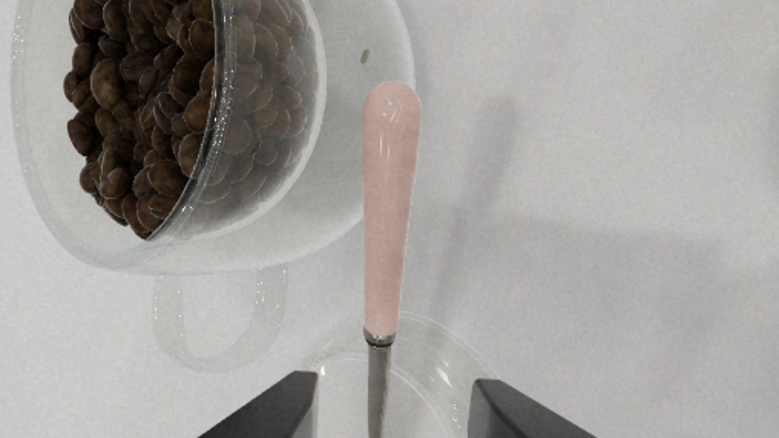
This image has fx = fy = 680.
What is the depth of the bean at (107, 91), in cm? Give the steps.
Physical span ≈ 1.1 cm
Endpoints: (99, 67), (113, 109)
Span in the image = √((113 − 99)² + (109 − 67)²) = 44 px
Depth = focal length × physical span ÷ span in the image = 680 × 1.1 ÷ 44 = 17.0 cm
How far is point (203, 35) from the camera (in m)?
0.134
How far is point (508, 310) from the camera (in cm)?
18.4
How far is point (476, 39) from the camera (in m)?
0.182
